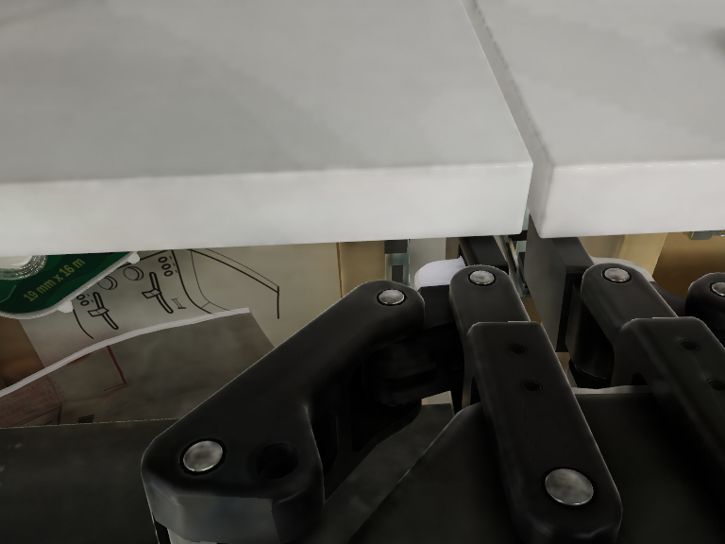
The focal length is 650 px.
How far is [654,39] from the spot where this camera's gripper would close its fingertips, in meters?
0.07

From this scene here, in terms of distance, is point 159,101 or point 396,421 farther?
point 159,101

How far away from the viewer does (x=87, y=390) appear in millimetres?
308

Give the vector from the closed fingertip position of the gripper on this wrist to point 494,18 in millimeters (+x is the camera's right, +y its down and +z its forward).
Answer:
(3, -66, 22)

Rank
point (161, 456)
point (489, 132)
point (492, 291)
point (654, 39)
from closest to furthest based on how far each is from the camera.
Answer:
1. point (161, 456)
2. point (492, 291)
3. point (489, 132)
4. point (654, 39)

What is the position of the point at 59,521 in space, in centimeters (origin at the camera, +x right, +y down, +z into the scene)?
(-6.6, 5.5, 14.4)

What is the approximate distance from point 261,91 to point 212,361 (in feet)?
0.61

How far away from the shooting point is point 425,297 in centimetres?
13.1

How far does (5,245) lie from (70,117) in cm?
3.3

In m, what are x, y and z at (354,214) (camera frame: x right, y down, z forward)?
(-0.002, -0.012, 0.140)

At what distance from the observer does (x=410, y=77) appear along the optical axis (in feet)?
0.54

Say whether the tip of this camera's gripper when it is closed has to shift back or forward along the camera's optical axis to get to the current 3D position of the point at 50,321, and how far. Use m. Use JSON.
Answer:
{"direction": "forward", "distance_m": 0.125}

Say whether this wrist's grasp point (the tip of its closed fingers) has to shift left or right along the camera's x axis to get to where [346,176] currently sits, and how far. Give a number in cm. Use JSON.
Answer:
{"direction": "left", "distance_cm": 4.0}

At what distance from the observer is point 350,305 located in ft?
0.39

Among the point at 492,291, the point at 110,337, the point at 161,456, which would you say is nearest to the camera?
the point at 161,456

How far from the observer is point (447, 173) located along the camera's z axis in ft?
0.44

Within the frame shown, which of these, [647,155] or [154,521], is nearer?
[154,521]

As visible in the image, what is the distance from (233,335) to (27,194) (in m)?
0.18

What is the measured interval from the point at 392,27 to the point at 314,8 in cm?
2.9

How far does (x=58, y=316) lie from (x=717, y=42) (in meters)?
0.27

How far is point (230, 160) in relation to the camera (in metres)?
0.14

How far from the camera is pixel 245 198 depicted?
136 mm

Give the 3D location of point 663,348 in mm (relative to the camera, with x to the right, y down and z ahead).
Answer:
(45, 11, 96)

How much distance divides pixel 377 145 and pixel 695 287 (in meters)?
0.07

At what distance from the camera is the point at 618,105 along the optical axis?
15.2 cm

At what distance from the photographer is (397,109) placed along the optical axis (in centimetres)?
15.1

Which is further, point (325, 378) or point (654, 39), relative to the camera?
point (654, 39)
